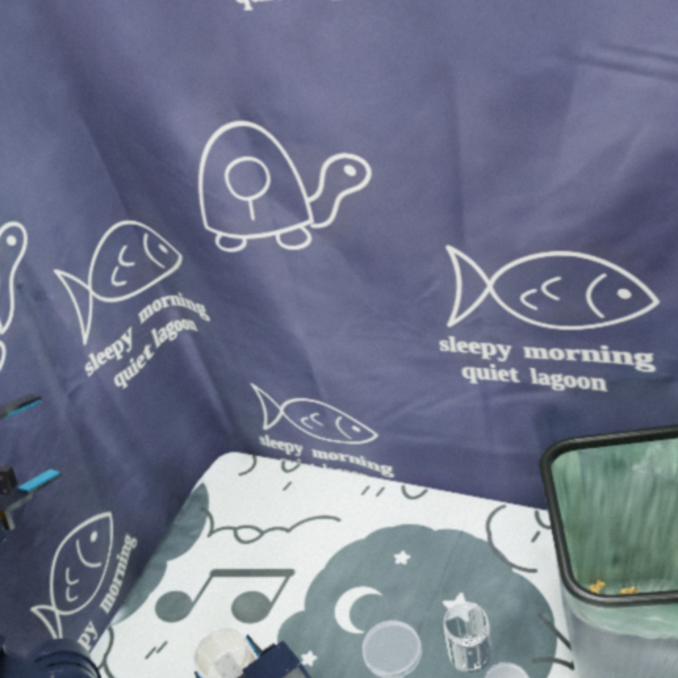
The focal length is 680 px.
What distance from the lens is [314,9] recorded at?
71.0cm

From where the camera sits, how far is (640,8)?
0.609 meters

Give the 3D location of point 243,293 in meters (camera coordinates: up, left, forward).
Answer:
(0.047, 0.136, 1.003)

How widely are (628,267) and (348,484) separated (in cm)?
61.5

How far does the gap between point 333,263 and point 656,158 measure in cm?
38.2

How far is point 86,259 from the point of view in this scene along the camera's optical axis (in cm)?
101.2

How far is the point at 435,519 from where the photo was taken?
3.545 feet

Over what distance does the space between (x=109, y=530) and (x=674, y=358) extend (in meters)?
0.851

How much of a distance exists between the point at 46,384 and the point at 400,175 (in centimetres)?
55.5

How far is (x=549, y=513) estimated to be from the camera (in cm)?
72.1

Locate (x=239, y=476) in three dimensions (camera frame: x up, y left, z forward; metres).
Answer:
(-0.273, 0.188, 1.252)

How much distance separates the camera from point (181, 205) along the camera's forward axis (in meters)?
0.953

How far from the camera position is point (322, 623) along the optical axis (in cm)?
96.8

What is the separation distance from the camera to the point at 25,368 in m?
0.918

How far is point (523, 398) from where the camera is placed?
3.067ft

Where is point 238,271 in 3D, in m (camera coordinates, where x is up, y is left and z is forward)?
(0.075, 0.139, 0.975)
